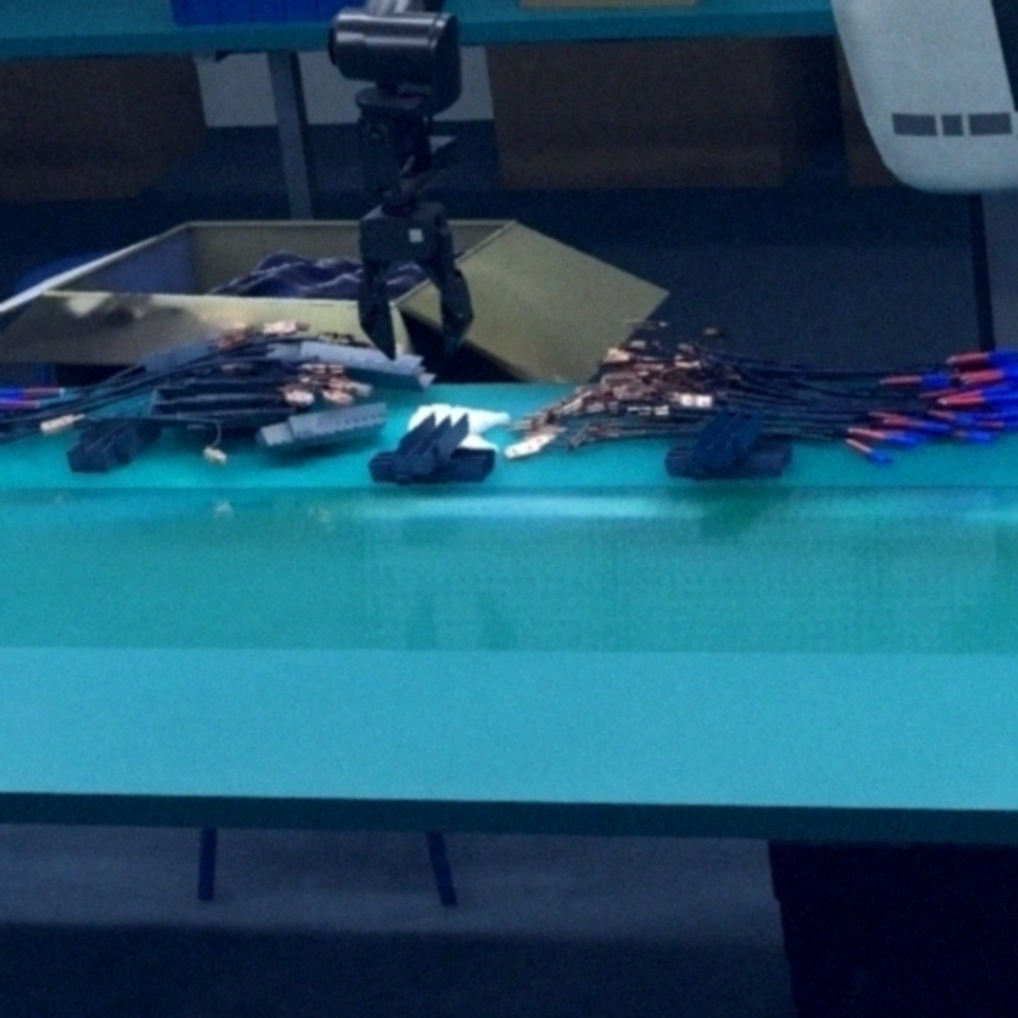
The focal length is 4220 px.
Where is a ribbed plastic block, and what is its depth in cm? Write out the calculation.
Pixel: (268, 436)
Edge pixels: (255, 439), (386, 418)
Apparent span = √((386 − 255)² + (439 − 418)²) = 133 px
True span ≈ 14.6 cm
Distance from the camera = focal length × true span / apparent span = 4220 × 14.6 / 133 = 463.2 cm
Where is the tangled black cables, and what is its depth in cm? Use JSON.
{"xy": [630, 394], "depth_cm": 466.3}
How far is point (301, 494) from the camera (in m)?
4.580
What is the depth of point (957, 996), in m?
4.750
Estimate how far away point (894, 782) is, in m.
3.701
